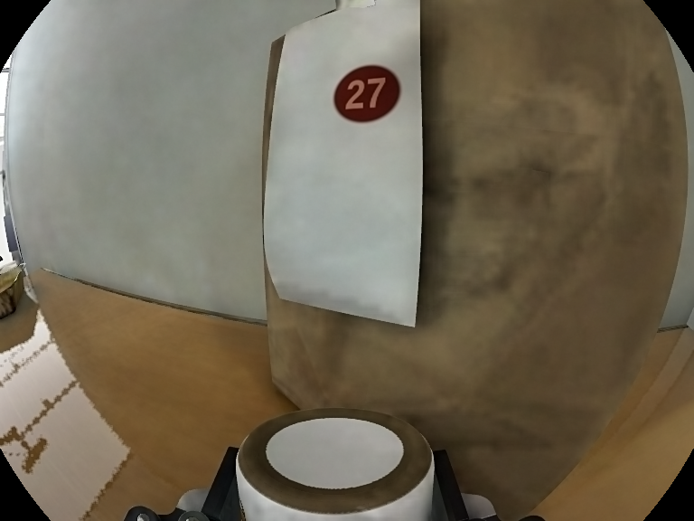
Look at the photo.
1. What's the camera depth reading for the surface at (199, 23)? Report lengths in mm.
225 millimetres
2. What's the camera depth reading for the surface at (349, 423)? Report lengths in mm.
105 millimetres
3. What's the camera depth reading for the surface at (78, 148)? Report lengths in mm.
325 millimetres
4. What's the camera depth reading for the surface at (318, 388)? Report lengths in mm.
190 millimetres
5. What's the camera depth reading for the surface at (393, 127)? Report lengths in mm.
97 millimetres
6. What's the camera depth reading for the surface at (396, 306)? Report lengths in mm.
118 millimetres
